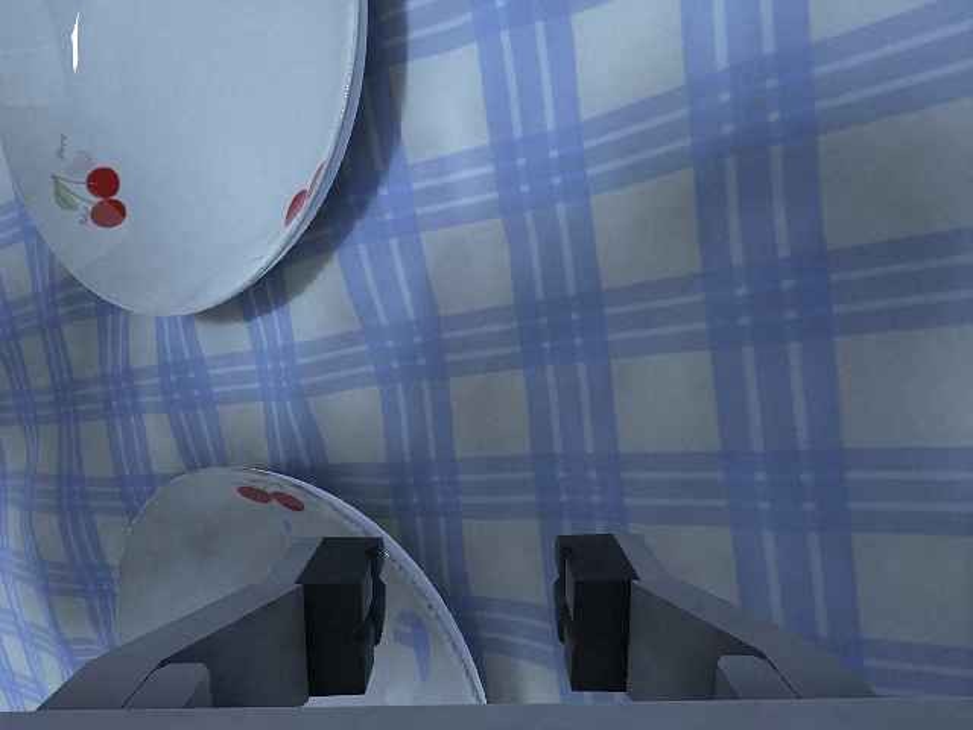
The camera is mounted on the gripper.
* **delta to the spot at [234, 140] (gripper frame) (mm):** 92 left, then 110 up, then 120 forward
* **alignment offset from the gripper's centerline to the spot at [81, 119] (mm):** 172 left, then 127 up
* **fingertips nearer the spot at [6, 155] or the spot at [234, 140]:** spot at [234, 140]
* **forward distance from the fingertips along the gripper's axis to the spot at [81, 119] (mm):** 150
